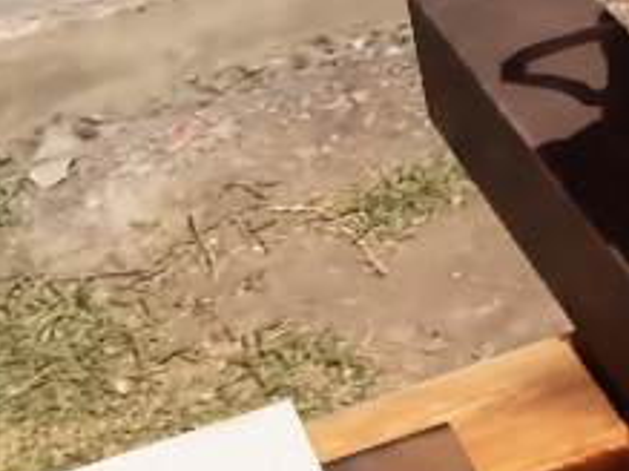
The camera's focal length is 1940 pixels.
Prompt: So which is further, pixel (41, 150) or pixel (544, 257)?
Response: pixel (41, 150)

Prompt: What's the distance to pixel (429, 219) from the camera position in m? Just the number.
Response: 2.02

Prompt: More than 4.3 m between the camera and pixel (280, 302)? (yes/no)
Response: no

